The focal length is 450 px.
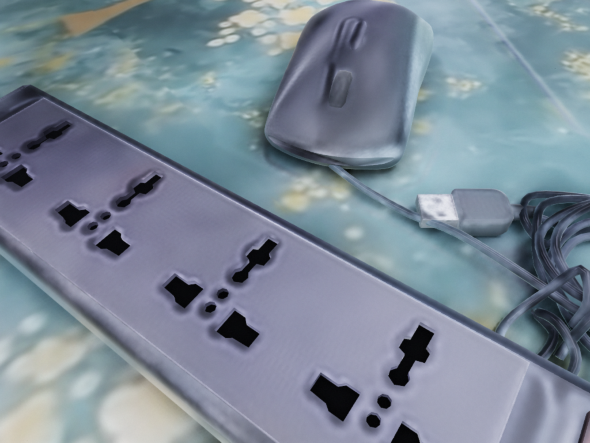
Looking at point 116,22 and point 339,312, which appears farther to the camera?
point 116,22

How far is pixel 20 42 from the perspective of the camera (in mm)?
249

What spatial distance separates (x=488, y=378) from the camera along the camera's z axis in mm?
97

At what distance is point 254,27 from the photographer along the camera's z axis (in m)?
0.25

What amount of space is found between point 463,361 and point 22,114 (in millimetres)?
165

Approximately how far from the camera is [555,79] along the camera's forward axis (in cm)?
21.1

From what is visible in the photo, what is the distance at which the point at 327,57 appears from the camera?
0.18 meters

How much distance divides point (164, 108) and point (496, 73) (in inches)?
6.24

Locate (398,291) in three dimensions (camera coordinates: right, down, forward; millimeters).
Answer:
(26, 17, 111)

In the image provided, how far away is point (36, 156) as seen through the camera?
0.482 ft

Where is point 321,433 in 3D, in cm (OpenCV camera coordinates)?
(0.5, 4.3, 9.1)

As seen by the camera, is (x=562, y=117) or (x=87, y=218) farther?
(x=562, y=117)

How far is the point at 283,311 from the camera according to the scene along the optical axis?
10.9 centimetres

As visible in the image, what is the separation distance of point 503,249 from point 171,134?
139 millimetres

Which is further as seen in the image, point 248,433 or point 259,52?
point 259,52

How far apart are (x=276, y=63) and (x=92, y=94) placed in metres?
0.09

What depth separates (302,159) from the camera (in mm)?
175
